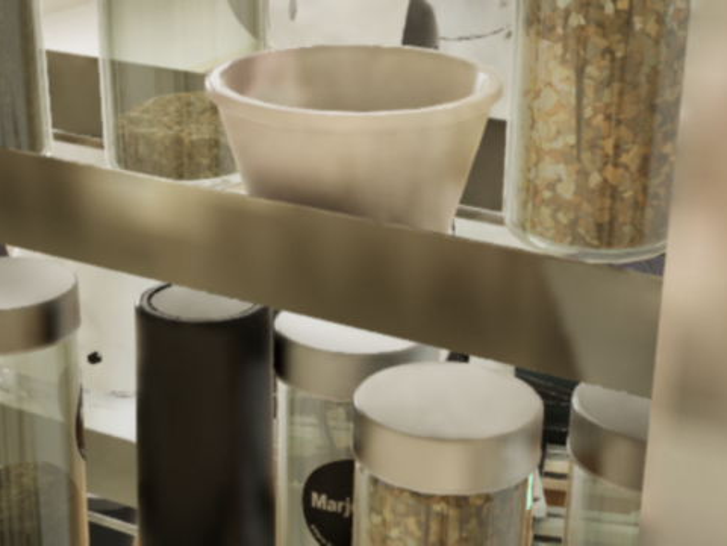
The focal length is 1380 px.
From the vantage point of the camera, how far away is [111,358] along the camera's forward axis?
0.645 metres

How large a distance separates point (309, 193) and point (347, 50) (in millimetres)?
60

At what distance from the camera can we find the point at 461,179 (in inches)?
12.35

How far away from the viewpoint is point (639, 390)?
0.265 metres

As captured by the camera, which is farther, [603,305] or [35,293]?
[35,293]

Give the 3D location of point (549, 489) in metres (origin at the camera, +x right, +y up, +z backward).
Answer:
(0.203, -0.237, -1.511)

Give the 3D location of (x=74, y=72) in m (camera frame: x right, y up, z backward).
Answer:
(-0.087, 0.061, -0.417)

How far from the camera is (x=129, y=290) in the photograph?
64.1 centimetres

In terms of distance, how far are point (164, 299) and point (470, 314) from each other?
12.1cm

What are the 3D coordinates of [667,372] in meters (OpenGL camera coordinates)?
(0.057, -0.019, -0.257)

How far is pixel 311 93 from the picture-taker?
0.345m

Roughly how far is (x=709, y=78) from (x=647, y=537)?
0.303 feet

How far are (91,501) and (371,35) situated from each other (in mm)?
308

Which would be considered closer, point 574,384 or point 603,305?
point 603,305

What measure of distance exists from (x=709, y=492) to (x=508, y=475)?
58 millimetres

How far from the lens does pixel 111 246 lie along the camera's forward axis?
32.0 centimetres

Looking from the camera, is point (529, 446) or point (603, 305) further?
point (529, 446)

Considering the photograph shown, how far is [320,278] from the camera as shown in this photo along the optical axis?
11.55 inches

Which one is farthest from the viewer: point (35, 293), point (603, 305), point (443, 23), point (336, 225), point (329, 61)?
point (443, 23)

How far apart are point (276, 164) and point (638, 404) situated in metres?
0.102

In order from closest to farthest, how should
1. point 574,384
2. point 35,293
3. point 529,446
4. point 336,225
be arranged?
point 336,225
point 529,446
point 35,293
point 574,384

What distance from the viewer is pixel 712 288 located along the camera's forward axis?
0.812 ft

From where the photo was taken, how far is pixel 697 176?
0.242 meters
